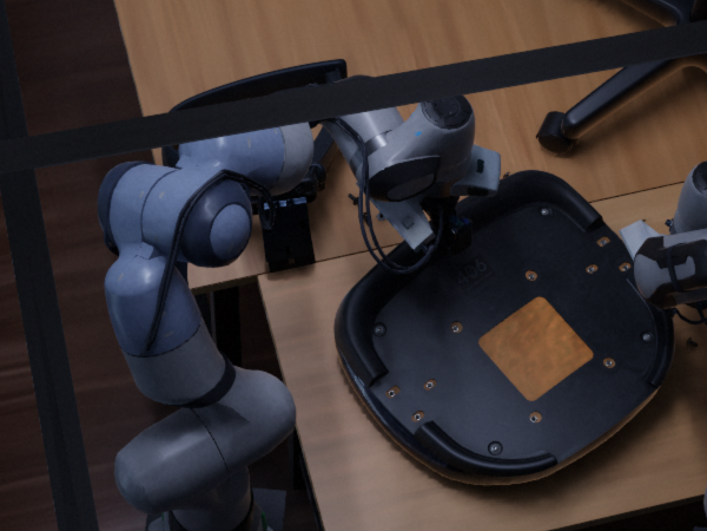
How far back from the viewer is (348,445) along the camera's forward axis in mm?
3652

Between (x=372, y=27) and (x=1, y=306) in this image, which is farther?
(x=1, y=306)

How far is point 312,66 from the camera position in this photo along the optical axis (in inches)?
151.22

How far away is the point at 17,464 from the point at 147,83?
33.78 inches

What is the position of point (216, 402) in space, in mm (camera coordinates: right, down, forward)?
(-174, 174, 3191)

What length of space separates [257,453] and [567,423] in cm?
54.2

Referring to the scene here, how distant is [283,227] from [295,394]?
0.248 metres

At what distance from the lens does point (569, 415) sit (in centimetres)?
359.5

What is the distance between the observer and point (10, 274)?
4611mm

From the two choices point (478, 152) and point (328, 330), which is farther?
point (328, 330)

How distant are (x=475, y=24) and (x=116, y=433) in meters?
1.035

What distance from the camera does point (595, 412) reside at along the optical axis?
11.801ft

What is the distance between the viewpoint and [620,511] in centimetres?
361.3

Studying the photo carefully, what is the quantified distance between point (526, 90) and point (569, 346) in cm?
49.0

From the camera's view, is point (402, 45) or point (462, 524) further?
point (402, 45)

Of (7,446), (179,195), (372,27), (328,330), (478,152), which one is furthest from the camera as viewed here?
(7,446)

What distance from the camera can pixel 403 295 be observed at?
3.670 meters

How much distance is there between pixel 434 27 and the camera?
3.988 metres

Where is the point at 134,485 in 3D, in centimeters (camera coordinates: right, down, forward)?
(-27.9, 28.1, 321.0)

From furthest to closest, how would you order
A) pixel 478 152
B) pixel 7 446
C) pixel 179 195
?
pixel 7 446 → pixel 478 152 → pixel 179 195

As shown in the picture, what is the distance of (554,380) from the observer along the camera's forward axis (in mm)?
3622

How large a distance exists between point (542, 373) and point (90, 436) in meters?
1.129

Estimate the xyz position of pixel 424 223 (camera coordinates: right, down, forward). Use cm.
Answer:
(9.9, -5.8, 347.8)
